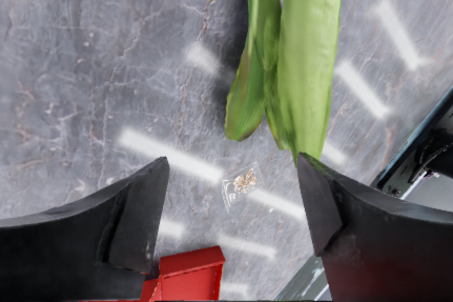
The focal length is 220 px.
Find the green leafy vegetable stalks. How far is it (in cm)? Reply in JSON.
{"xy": [272, 62], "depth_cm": 18.0}
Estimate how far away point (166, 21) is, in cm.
17.0
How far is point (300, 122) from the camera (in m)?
0.18
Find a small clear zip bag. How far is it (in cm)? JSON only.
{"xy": [243, 181], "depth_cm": 25.2}
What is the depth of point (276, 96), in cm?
19.3
